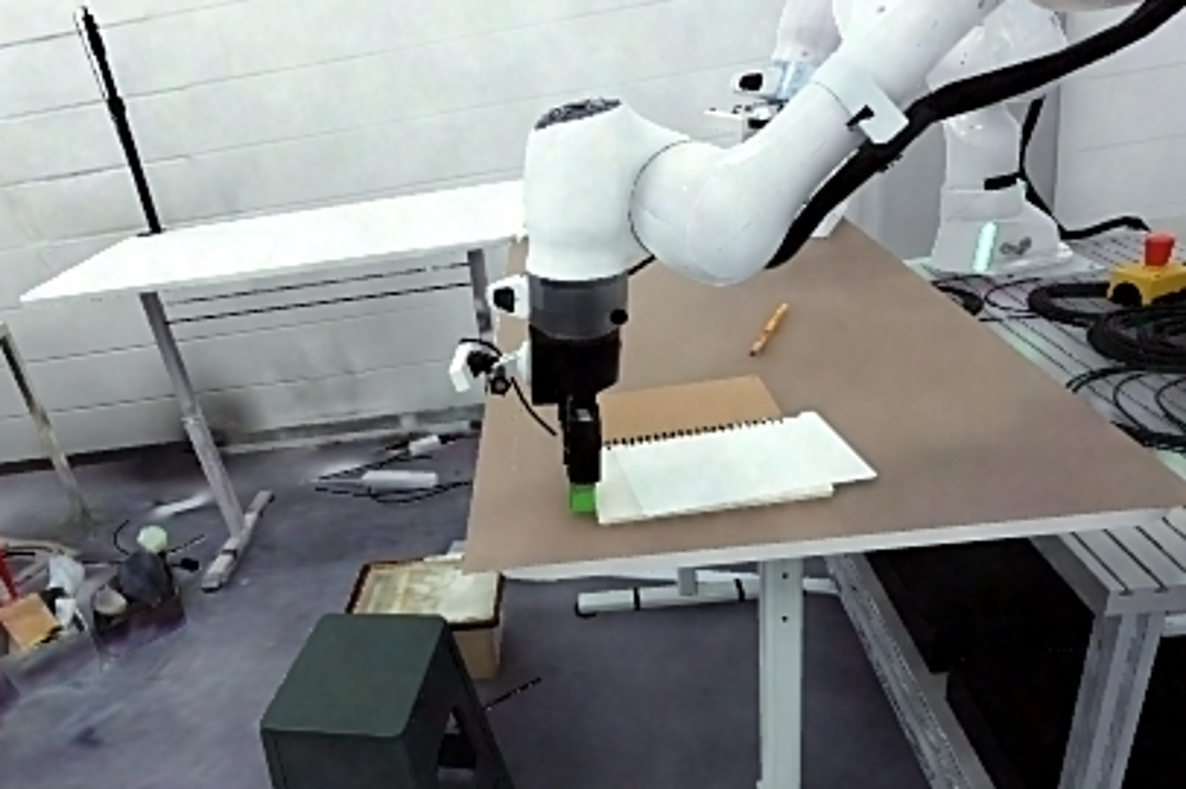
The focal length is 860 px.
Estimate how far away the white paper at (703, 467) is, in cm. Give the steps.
Actual size ≈ 20.8 cm
Endpoints: (628, 481), (843, 443)
Size in pixels = √((843 - 628)² + (481 - 443)²) = 218 px
Depth = focal length × actual size / size in pixels = 860 × 20.8 / 218 = 82.1 cm
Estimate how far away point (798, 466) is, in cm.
80.2
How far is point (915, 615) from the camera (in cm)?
160.2
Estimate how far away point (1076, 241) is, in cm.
162.3
